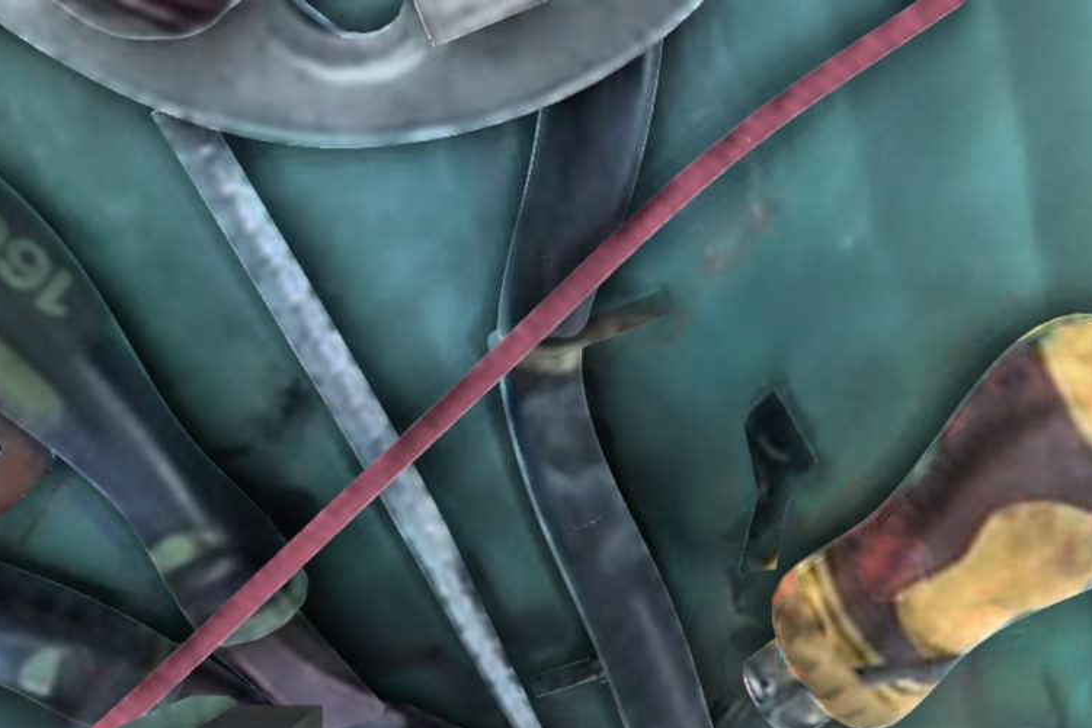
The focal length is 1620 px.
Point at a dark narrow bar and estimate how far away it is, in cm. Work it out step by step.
Position in the image: (572, 676)
Opposite edges: (532, 692), (601, 664)
Size in the image = sqrt((601 - 532)^2 + (692 - 664)^2) = 74 px
Physical size ≈ 1.2 cm
Depth = focal length * physical size / size in the image = 1620 * 1.2 / 74 = 26.3 cm
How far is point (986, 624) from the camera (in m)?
0.221
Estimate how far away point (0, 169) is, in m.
0.201
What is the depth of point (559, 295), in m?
0.203
